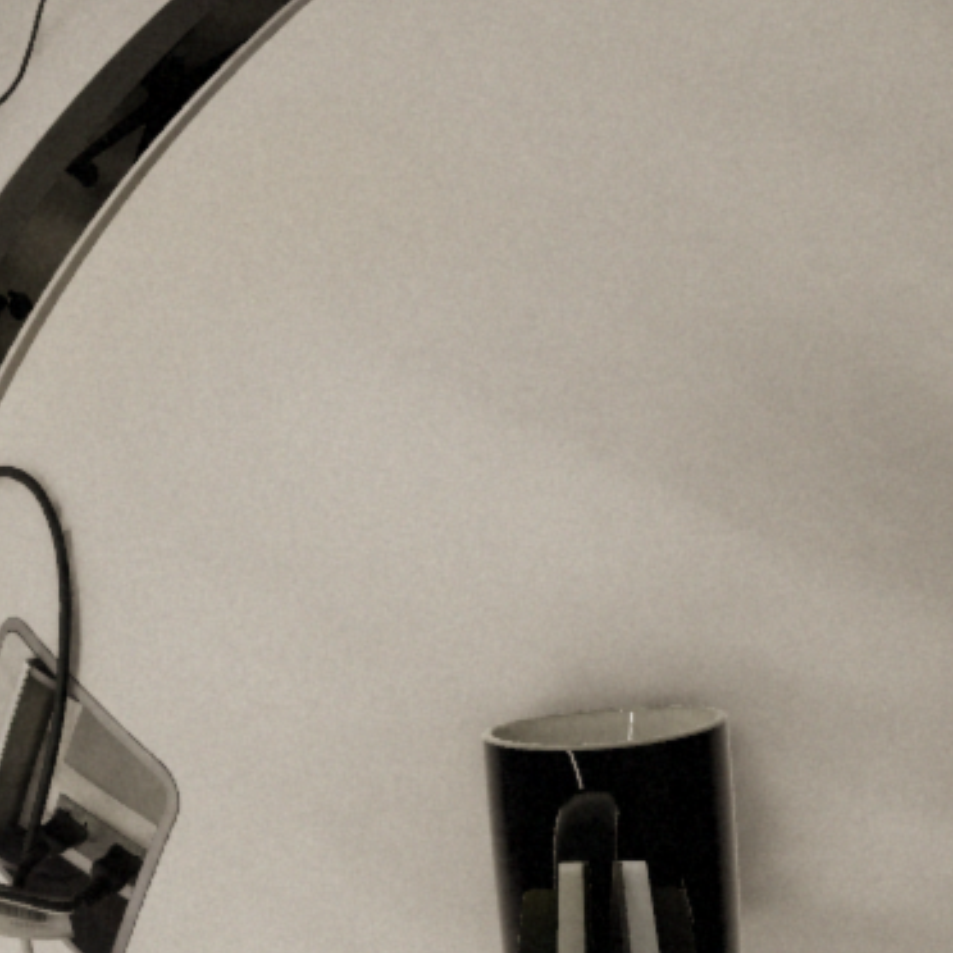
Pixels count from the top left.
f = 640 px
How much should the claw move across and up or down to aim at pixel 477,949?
Needs 45mm left and 127mm down to point at pixel 477,949.
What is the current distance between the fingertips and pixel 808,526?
180mm.
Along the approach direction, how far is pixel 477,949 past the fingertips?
84mm in the pointing direction.
